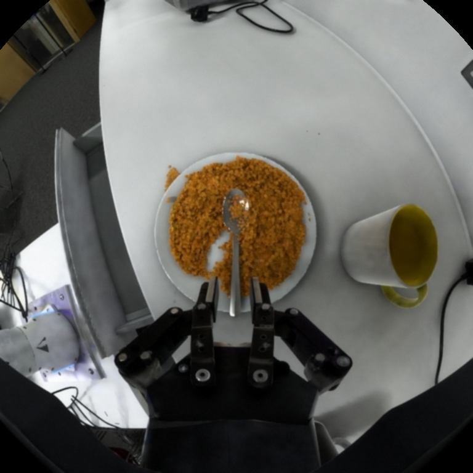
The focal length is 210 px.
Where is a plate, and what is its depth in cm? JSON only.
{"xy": [207, 243], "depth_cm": 24.2}
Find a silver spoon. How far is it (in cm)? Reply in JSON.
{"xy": [236, 307], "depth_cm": 21.5}
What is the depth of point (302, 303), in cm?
23.5
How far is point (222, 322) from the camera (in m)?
0.235
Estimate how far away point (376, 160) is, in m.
0.257
